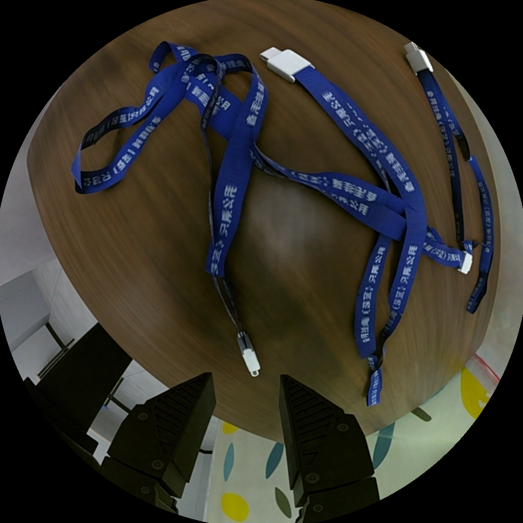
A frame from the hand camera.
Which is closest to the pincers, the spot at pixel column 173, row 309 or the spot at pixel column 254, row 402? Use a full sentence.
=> Between the spot at pixel column 173, row 309 and the spot at pixel column 254, row 402, the closer to the fingers is the spot at pixel column 173, row 309.
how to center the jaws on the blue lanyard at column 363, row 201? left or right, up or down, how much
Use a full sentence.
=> For a straight-on approach to the blue lanyard at column 363, row 201, shift the end effector 0.083 m right and 0.124 m up.
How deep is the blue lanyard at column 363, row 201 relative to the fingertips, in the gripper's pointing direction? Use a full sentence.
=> Counting only the direction the gripper points, the blue lanyard at column 363, row 201 is ahead of the jaw tips by 0.017 m.
